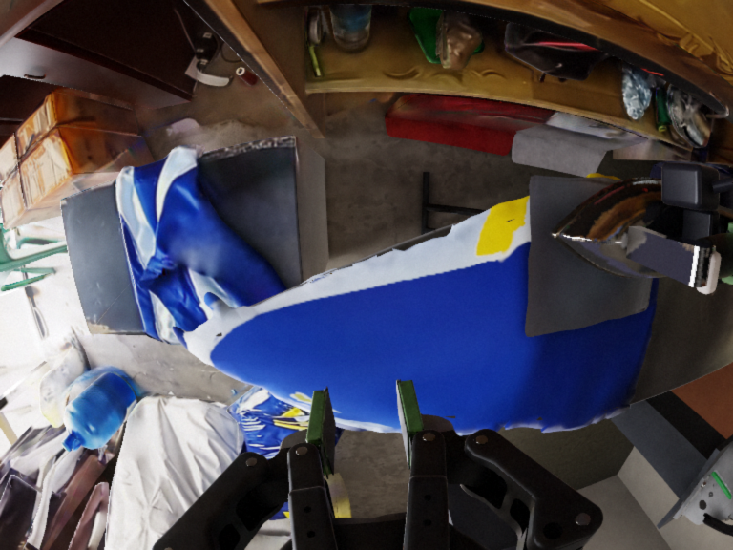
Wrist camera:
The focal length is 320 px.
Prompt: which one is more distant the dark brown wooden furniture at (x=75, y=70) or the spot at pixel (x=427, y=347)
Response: dark brown wooden furniture at (x=75, y=70)

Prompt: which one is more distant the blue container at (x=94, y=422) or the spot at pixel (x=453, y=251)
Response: blue container at (x=94, y=422)

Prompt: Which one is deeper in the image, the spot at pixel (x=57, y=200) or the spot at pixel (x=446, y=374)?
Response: spot at pixel (x=57, y=200)

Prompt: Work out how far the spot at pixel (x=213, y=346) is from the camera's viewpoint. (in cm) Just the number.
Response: 27.6

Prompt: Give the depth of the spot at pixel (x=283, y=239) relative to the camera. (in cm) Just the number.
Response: 48.2

